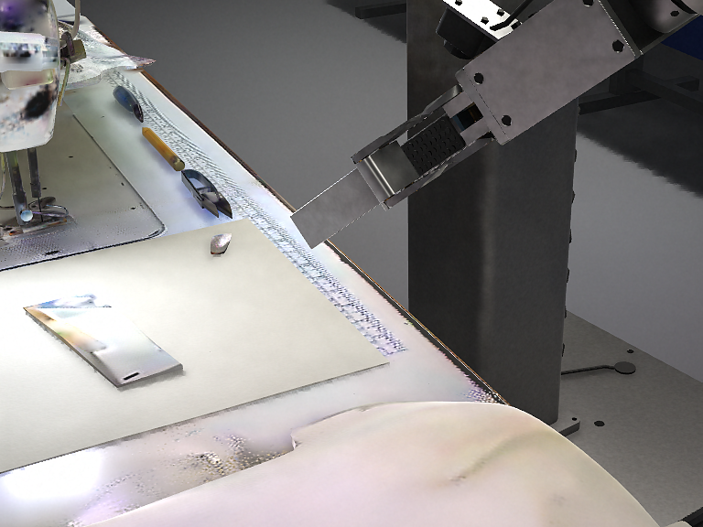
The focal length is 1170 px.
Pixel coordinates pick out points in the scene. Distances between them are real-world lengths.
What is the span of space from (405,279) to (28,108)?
1625mm

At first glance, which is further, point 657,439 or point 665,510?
point 657,439

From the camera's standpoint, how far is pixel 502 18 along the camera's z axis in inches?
22.26

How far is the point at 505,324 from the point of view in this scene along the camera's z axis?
4.295ft

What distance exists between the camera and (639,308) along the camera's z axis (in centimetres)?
234.4

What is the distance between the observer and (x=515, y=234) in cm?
126.5

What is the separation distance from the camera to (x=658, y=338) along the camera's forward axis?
2.241m

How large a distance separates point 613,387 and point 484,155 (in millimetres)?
466

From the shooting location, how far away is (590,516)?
584 mm

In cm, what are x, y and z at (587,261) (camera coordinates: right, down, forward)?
(51.3, -0.5, 253.6)

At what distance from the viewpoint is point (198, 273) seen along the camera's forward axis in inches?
35.10

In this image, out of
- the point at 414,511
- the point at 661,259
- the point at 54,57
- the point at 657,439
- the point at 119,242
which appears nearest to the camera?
the point at 414,511

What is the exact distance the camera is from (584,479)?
0.613m

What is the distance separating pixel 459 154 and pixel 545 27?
0.077 meters

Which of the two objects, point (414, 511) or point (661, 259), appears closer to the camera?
point (414, 511)

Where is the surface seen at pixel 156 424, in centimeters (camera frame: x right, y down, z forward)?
(-12.0, 9.9, 71.6)

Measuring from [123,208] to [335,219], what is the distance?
43.9cm
